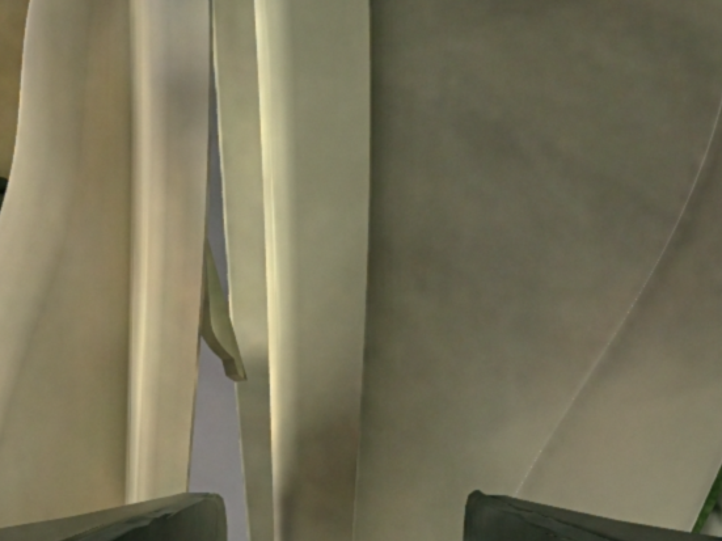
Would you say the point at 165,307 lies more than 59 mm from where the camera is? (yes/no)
Yes
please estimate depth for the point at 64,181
109 mm
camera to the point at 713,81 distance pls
105 mm
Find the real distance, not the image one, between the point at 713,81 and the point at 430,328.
45 mm
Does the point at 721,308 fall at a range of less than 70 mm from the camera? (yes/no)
No
